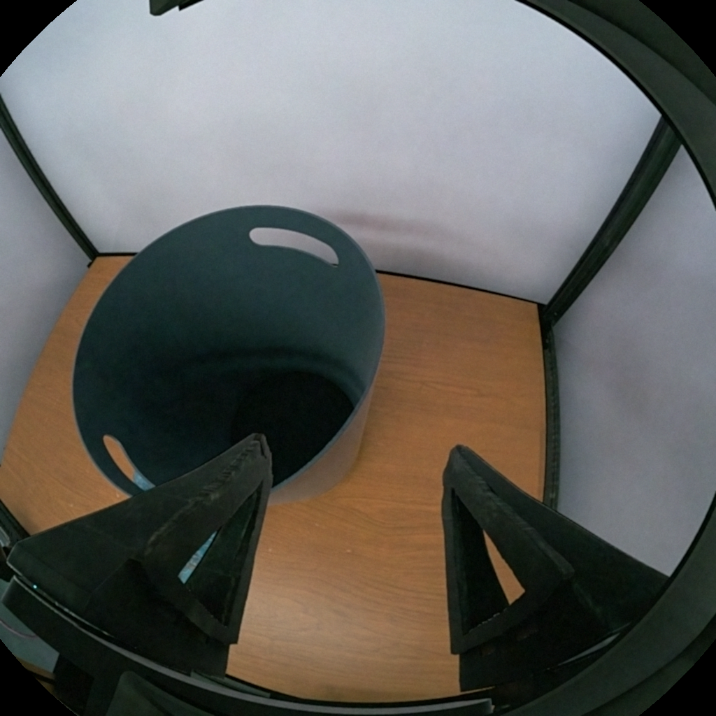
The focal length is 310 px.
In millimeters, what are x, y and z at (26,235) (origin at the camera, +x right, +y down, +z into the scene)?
(-834, -309, 422)

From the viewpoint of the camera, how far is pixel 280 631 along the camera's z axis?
298 millimetres

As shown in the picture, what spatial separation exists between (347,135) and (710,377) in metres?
0.52

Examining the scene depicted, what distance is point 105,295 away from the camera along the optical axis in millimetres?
190

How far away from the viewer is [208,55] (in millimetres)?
240

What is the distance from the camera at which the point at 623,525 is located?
24.8 centimetres

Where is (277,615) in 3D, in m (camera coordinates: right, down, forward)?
(-0.108, 0.344, 0.310)

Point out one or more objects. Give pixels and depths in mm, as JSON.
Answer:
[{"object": "dark grey trash bin", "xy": [225, 318], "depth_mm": 326}]

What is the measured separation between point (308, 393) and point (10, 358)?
0.82 m

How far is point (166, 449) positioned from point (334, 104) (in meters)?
0.44

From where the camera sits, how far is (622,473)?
28.4 centimetres

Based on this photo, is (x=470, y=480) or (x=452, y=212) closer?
(x=470, y=480)

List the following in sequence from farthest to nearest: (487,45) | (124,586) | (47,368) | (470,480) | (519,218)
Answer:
(47,368)
(519,218)
(487,45)
(470,480)
(124,586)

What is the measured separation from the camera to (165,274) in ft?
0.78

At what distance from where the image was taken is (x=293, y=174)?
0.42 metres

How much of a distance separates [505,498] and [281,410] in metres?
0.41

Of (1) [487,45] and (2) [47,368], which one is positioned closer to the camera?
(1) [487,45]

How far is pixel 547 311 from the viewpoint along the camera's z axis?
53.4cm
